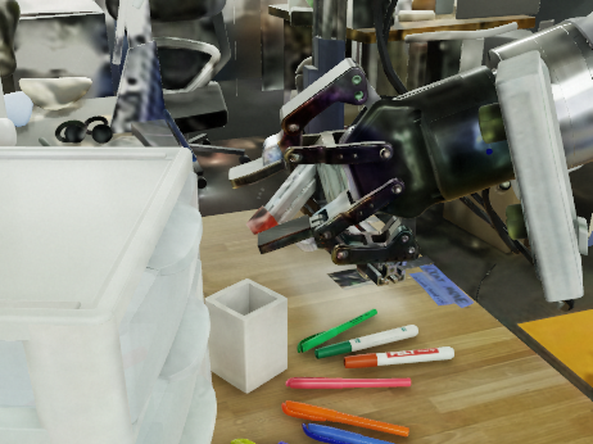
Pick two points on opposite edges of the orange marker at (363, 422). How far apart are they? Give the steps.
True span ≈ 7.3 cm
Edge pixels: (336, 416), (407, 432)
Apparent span = √((407 − 336)² + (432 − 416)²) = 73 px
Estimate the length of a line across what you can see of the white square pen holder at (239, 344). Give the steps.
True span ≈ 12.5 cm
Edge pixels: (244, 279), (253, 389)
Apparent span = √((253 − 244)² + (389 − 279)²) = 110 px
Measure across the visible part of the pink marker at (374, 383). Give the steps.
True span ≈ 7.5 cm
Edge pixels: (343, 383), (410, 383)
Apparent span = 410 − 343 = 67 px
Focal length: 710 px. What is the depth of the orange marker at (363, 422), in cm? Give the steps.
Distance from the camera = focal length × true span / apparent span = 710 × 7.3 / 73 = 71.0 cm
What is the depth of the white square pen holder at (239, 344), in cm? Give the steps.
Distance from the camera = focal length × true span / apparent span = 710 × 12.5 / 110 = 80.7 cm
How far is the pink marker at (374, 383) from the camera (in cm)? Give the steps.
Distance from the camera = focal length × true span / apparent span = 710 × 7.5 / 67 = 79.5 cm
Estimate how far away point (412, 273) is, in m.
1.02
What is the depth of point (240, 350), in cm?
76.1
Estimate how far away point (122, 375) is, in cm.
37.8
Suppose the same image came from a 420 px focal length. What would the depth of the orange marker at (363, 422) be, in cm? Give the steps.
Distance from the camera = focal length × true span / apparent span = 420 × 7.3 / 73 = 42.0 cm
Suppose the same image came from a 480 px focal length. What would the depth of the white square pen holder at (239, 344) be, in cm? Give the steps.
Distance from the camera = focal length × true span / apparent span = 480 × 12.5 / 110 = 54.5 cm
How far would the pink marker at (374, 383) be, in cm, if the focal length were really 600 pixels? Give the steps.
Distance from the camera = focal length × true span / apparent span = 600 × 7.5 / 67 = 67.2 cm
